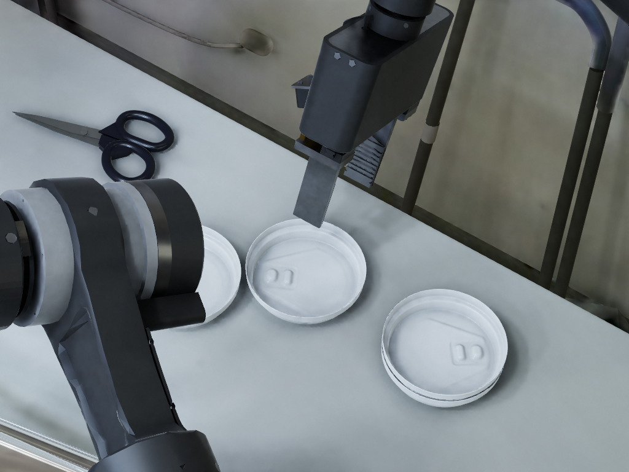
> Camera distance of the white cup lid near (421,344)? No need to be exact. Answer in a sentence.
From the lens, the white cup lid near (421,344) is about 112 cm away.
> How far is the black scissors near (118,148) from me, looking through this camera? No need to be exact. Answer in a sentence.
The camera is separated from the black scissors near (118,148) by 122 cm.
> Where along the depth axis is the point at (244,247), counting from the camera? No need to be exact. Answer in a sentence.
From the lens, the point at (244,247) is about 117 cm away.
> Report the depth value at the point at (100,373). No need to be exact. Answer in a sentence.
The point at (100,373) has a depth from the camera of 59 cm.
